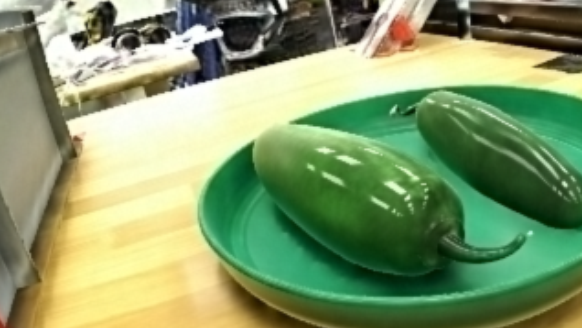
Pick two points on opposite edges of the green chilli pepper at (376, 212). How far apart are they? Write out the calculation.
Real span ≈ 3.9 cm
Edge pixels: (349, 259), (411, 155)
Span in pixels = √((411 − 349)² + (259 − 155)²) = 121 px
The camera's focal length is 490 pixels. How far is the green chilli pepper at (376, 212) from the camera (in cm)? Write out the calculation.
Depth = focal length × real span ÷ span in pixels = 490 × 3.9 ÷ 121 = 15.8 cm
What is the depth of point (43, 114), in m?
0.31
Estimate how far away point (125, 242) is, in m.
0.22
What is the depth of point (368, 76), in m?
0.43
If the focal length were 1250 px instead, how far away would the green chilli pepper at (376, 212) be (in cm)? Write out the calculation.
Depth = focal length × real span ÷ span in pixels = 1250 × 3.9 ÷ 121 = 40.3 cm
